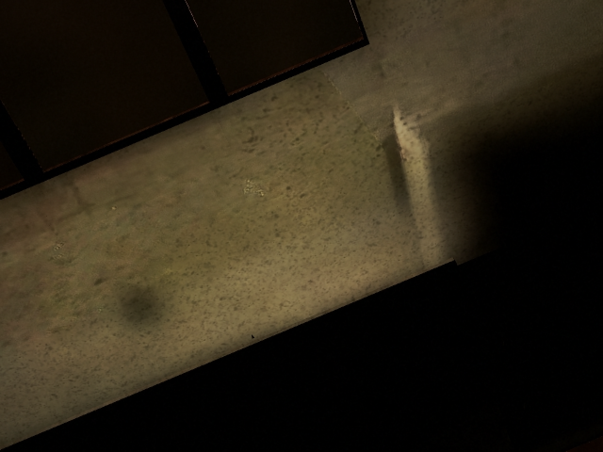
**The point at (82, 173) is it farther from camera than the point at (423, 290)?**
No

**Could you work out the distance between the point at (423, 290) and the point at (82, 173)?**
~0.81 m

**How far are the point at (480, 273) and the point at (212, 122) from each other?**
Somewhere around 0.76 m.

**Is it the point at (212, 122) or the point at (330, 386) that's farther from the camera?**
I'd go with the point at (330, 386).

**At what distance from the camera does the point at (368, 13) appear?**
Looks like 2.39 m.

